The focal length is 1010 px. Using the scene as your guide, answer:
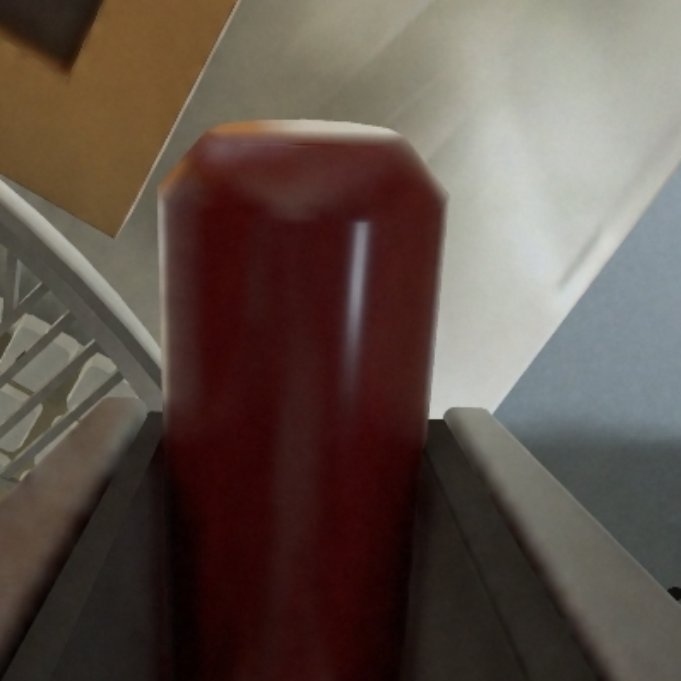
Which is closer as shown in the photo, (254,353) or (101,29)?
(254,353)

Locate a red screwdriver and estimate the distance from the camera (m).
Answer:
(315, 387), 0.068 m

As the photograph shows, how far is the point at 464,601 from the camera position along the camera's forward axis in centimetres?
5.9

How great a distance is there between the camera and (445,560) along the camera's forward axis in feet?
0.22

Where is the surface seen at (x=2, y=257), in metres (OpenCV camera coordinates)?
(-0.088, -0.022, 0.259)

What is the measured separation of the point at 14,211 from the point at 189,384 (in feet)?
0.37

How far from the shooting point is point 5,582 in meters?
0.05

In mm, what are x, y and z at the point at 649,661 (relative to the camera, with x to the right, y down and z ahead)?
(13, 14, 44)

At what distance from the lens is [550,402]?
644 mm

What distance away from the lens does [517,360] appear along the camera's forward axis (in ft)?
0.90

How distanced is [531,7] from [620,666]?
8.78 inches

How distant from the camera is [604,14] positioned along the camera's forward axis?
0.25 metres

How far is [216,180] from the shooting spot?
6.6 centimetres

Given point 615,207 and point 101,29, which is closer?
point 101,29

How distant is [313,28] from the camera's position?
244 millimetres

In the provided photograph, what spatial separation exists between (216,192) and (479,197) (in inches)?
7.86

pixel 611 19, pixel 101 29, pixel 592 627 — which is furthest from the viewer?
pixel 611 19
